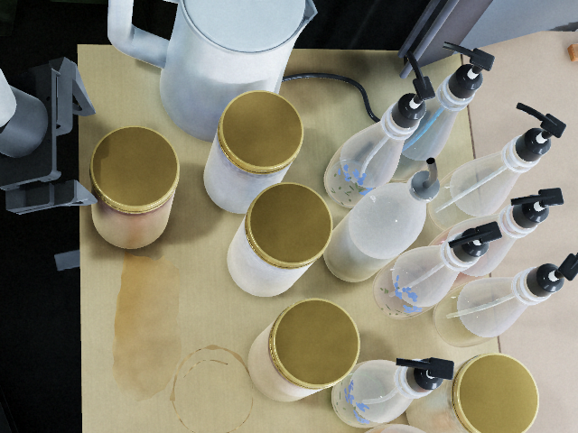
**Question:** Which sits closer to the camera, the clear pump bottle at (x=478, y=301) or the point at (x=297, y=70), in this frame?
**Answer:** Comparing how far the clear pump bottle at (x=478, y=301) and the point at (x=297, y=70) are from the camera, the nearer is the clear pump bottle at (x=478, y=301).

**Question:** Of the two, the frosted pourer bottle at (x=380, y=236) and the point at (x=400, y=329), which is closest to the camera?
**Answer:** Between the frosted pourer bottle at (x=380, y=236) and the point at (x=400, y=329), the one more in the foreground is the frosted pourer bottle at (x=380, y=236).

**Question:** whether the point at (x=82, y=220) is farther from the viewer than the point at (x=18, y=367)
Return a boolean.
**Answer:** False

**Question:** Work out how far the clear pump bottle at (x=478, y=301) is from the frosted pourer bottle at (x=380, y=236). Report lengths in cm.
**Answer:** The actual distance between the clear pump bottle at (x=478, y=301) and the frosted pourer bottle at (x=380, y=236) is close to 14 centimeters.

